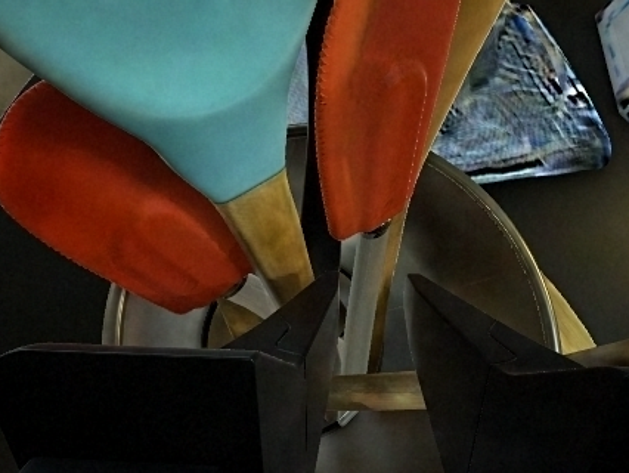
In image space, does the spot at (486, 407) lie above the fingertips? no
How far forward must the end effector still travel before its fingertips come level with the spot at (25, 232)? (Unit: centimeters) approximately 12.0 centimeters
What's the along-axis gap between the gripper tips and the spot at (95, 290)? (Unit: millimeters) approximately 107 millimeters
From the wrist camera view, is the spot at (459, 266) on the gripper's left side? no
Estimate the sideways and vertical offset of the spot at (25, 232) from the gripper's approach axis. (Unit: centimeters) left 22.3 centimeters and down 3.1 centimeters
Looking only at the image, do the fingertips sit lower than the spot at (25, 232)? yes
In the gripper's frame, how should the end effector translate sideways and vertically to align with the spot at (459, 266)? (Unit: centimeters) right 4.5 centimeters and down 1.9 centimeters
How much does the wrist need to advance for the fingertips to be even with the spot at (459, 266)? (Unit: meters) approximately 0.057 meters
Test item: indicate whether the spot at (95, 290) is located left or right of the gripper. left
